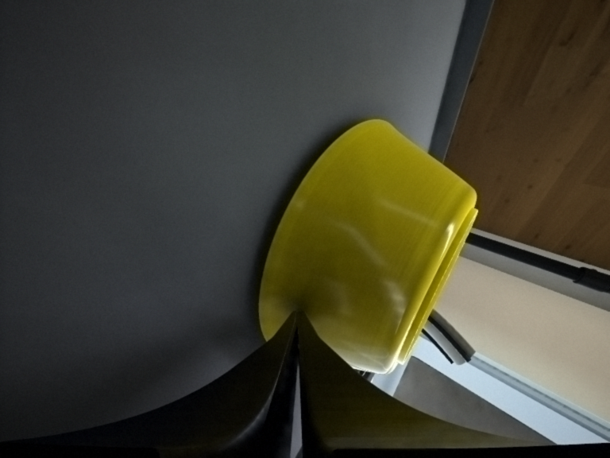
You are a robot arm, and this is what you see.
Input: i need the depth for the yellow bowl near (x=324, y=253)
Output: About 11.1 cm.
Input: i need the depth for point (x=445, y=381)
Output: About 55.8 cm.
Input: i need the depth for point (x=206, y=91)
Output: About 7.1 cm.
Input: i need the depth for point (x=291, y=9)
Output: About 8.4 cm.
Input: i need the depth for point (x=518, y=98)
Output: About 141.6 cm.
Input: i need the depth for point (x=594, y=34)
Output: About 113.2 cm.
